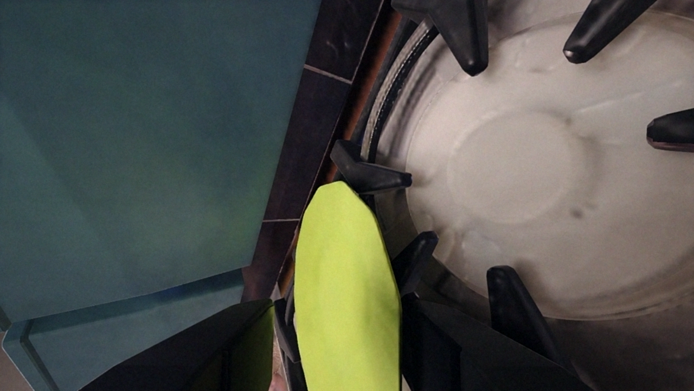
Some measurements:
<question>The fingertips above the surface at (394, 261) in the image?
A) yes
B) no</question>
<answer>B</answer>
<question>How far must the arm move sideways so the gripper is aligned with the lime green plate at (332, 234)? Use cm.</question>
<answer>left by 0.6cm</answer>
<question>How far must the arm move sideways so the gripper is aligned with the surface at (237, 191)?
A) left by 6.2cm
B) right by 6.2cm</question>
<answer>A</answer>
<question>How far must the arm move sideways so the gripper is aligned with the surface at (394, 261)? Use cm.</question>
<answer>right by 1.7cm</answer>
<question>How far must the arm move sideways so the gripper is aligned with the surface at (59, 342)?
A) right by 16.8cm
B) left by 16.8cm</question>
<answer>B</answer>
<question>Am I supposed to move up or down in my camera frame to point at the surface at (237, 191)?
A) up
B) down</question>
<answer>A</answer>
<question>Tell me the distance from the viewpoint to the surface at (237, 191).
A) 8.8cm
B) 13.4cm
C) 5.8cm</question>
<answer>B</answer>
